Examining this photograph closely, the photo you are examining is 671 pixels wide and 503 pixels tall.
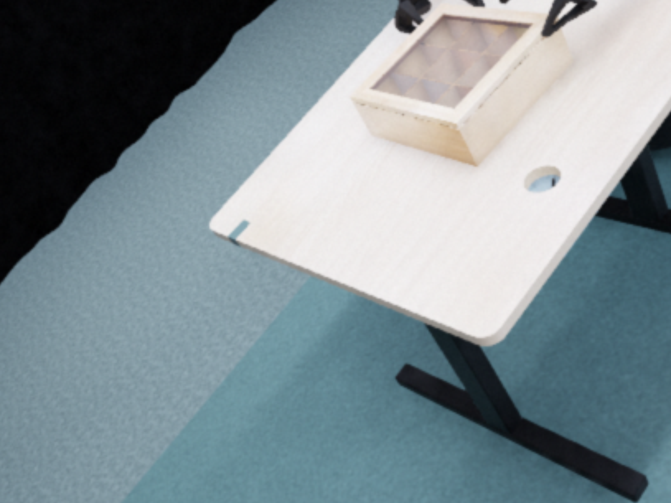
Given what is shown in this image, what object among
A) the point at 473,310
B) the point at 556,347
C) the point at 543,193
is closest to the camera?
the point at 473,310

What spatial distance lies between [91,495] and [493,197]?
4.445 feet

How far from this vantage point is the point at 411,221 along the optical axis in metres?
1.24

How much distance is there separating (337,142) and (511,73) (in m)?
0.33

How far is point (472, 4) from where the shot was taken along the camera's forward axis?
1.49m

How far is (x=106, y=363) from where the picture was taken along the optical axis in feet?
7.78

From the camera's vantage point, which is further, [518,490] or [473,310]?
[518,490]

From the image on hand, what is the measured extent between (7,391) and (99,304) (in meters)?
0.37

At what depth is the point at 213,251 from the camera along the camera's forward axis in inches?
98.35

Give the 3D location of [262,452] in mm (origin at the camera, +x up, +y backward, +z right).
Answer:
(-447, -1916, -163)

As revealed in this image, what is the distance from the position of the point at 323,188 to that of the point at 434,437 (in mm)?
634

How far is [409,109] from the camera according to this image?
126.9 cm

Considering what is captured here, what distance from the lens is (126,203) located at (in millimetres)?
2912

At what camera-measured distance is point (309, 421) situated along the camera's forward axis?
1.92m

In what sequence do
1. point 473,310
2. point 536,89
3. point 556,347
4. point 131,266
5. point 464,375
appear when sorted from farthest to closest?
point 131,266 → point 556,347 → point 464,375 → point 536,89 → point 473,310

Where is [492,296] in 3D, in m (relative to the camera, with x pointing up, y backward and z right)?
(-0.054, -1.087, 0.191)

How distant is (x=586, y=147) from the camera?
3.893 feet

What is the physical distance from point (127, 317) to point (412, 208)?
1433mm

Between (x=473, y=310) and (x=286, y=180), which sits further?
(x=286, y=180)

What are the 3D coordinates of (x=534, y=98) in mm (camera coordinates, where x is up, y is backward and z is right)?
(225, -1288, 290)

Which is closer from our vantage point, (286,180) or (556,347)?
(286,180)

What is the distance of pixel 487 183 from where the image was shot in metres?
1.22

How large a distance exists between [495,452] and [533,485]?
3.94 inches
